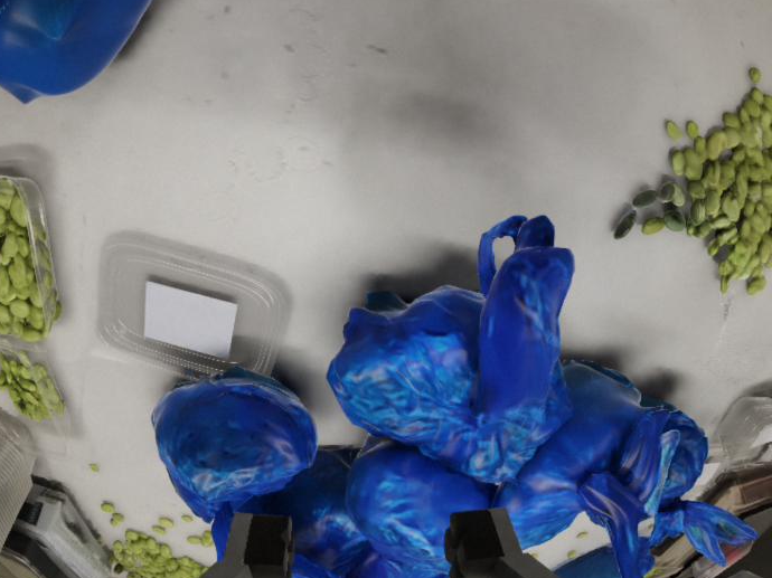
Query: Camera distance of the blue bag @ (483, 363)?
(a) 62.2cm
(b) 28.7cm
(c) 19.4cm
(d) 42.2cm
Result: (c)
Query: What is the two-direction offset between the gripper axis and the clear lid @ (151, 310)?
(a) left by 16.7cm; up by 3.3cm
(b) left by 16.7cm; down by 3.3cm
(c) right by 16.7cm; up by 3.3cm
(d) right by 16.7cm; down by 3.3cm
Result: (b)
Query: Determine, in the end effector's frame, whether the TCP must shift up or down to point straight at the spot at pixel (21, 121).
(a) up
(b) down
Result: (a)
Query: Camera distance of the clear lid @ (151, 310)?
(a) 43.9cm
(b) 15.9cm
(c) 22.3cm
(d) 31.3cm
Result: (d)
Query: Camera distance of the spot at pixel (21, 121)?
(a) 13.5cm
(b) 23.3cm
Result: (b)
